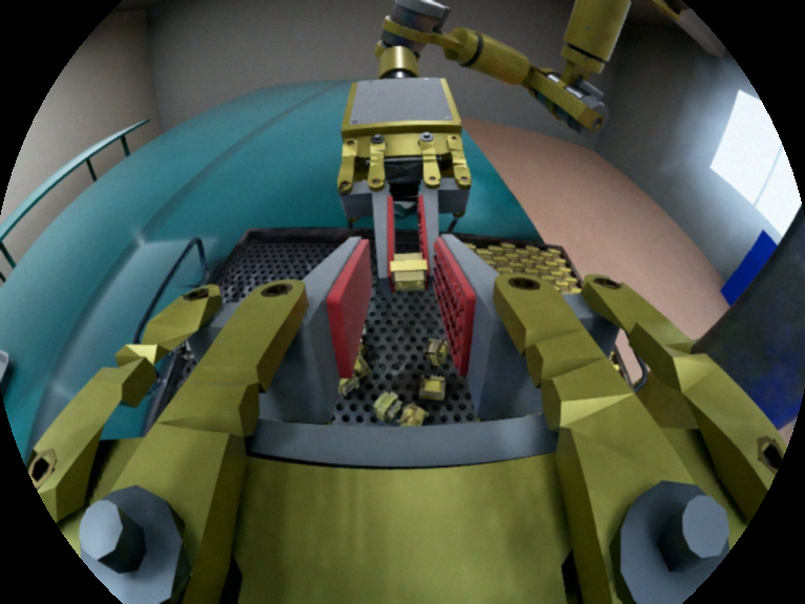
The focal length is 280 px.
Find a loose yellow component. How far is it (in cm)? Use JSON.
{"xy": [403, 274], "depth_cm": 13.6}
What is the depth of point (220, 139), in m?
0.643
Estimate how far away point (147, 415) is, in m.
0.161
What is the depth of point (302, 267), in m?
0.283
